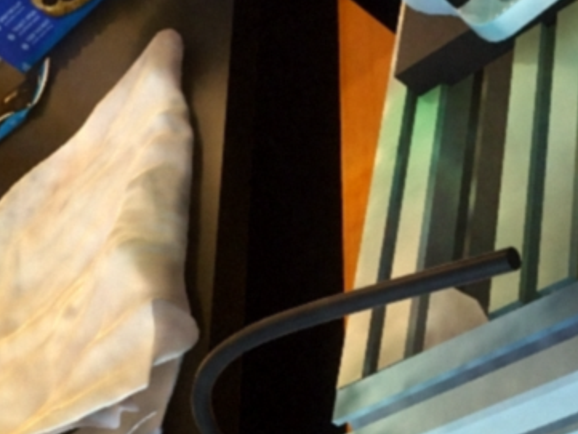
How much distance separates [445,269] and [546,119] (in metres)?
0.127

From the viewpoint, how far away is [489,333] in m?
0.497

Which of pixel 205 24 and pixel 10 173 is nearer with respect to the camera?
pixel 205 24

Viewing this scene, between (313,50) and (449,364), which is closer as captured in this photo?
(449,364)

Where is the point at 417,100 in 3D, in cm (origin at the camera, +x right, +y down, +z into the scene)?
(5.4, -4.9, 63.5)

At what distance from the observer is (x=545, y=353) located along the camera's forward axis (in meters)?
0.470

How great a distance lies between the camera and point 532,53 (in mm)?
568

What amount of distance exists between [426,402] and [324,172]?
1.403 ft

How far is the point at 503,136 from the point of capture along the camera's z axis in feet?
2.033

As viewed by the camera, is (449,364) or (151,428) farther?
(151,428)

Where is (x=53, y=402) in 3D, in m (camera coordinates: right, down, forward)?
(-0.111, 0.087, 0.719)

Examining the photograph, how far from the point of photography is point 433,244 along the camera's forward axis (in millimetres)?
561

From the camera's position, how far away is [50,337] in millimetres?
829

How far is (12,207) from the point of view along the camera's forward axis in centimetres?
96.2

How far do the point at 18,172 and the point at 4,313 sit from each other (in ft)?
0.606

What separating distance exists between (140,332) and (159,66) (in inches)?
9.44

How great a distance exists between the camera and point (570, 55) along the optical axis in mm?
547
